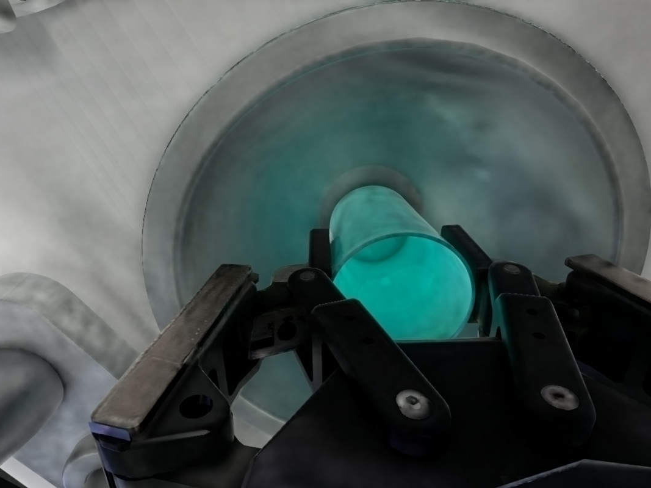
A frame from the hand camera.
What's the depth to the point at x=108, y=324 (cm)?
The depth is 14.9 centimetres.
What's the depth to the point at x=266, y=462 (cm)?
Roughly 7.0 centimetres from the viewpoint.
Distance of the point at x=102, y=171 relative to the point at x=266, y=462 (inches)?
3.9 inches
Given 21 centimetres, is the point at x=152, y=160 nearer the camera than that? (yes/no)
Yes
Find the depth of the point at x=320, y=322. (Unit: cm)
The point at x=320, y=322 sits about 9.8 centimetres away.
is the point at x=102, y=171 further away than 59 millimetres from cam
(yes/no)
Yes
